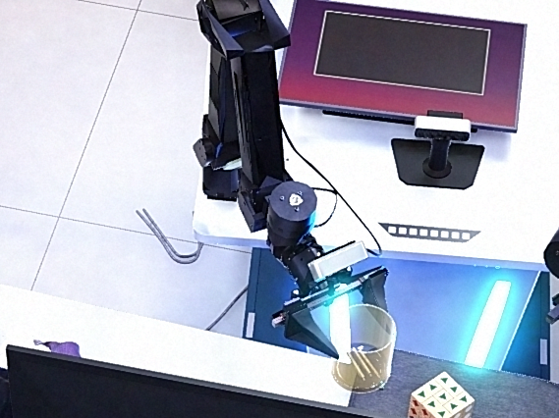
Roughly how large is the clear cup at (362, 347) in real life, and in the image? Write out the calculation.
True size ≈ 11.4 cm
Opposite edges: (358, 393), (367, 304)
Size in pixels = √((367 - 358)² + (393 - 304)²) = 89 px
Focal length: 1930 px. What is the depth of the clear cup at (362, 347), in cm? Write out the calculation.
Depth = focal length × true size / size in pixels = 1930 × 11.4 / 89 = 247.2 cm
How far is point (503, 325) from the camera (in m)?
3.06
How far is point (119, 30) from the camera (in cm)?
403.7
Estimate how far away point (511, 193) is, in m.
2.77
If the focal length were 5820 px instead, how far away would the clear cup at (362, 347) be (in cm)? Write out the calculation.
Depth = focal length × true size / size in pixels = 5820 × 11.4 / 89 = 745.5 cm
